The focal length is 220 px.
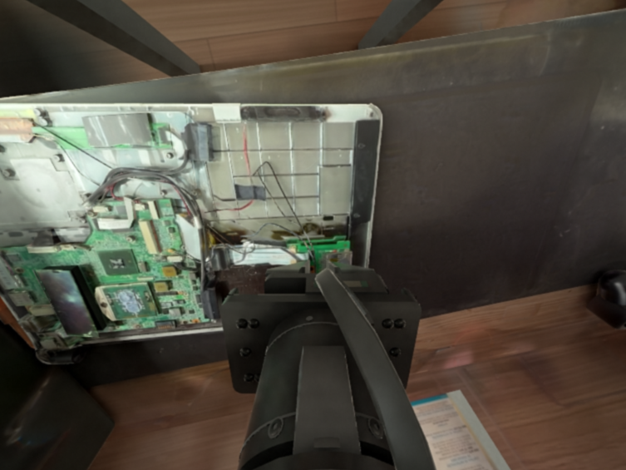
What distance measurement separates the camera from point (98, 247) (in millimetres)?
187

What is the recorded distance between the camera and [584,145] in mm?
219

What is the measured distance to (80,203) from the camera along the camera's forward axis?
178 millimetres

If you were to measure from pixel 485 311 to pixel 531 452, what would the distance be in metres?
0.159

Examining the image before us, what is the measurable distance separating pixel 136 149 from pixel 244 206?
8.7cm

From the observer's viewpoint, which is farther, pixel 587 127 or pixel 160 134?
pixel 587 127

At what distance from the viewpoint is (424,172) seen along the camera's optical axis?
21.1 cm

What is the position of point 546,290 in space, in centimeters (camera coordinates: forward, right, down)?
(30.0, 32.4, 7.8)

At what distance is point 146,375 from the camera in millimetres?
277

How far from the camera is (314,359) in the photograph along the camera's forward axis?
2.86 inches

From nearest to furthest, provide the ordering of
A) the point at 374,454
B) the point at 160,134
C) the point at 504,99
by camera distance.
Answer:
1. the point at 374,454
2. the point at 160,134
3. the point at 504,99

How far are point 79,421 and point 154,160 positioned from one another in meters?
0.332

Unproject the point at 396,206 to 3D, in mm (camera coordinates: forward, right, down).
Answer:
(222, 85, -29)

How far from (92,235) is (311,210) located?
185 mm

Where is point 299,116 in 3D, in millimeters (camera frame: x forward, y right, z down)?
(165, -10, -90)

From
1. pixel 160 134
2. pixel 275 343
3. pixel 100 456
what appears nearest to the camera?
pixel 275 343

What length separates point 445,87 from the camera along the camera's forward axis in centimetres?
18.3

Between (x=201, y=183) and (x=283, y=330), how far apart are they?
14.2 cm

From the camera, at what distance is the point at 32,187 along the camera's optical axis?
16.9 centimetres

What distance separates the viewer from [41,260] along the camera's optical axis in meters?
0.185

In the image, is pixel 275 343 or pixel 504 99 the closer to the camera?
pixel 275 343

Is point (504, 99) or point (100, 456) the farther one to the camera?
point (100, 456)

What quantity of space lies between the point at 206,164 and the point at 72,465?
14.76 inches
